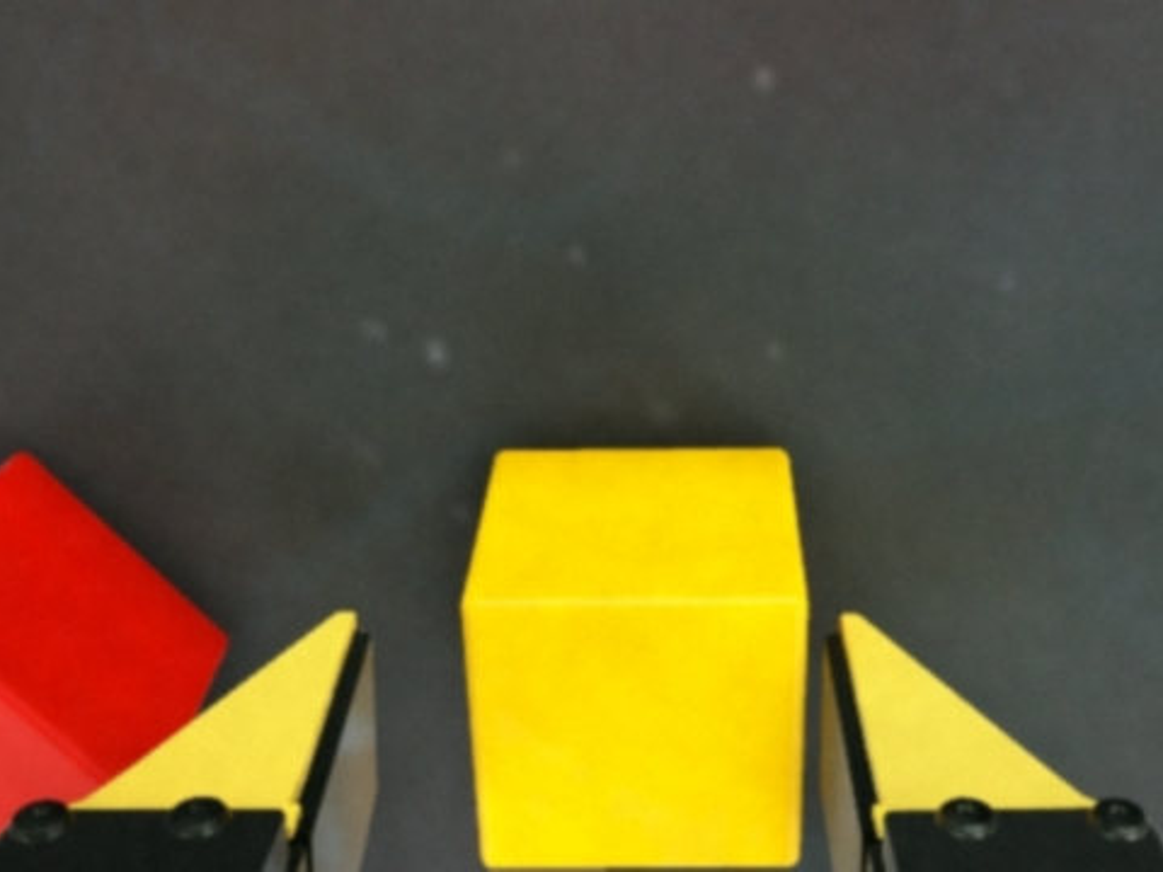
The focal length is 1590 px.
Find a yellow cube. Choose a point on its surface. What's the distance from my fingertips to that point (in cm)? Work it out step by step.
Where the fingertips would meet: pixel (606, 706), depth ~ 15.3 cm
Yellow cube: pixel (599, 628), depth ~ 13.8 cm
Ahead = object depth - fingertip depth = 13.8 - 15.3 = -1.5 cm
Right of the fingertips ~ 0.0 cm
Down from the fingertips ~ -0.9 cm
Distance = sqrt(ahead**2 + right**2 + down**2) = sqrt((-1.5)**2 + 0.0**2 + (-0.9)**2) = 1.7 cm
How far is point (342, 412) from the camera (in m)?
0.162
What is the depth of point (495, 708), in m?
0.142
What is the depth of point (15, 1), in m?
0.144
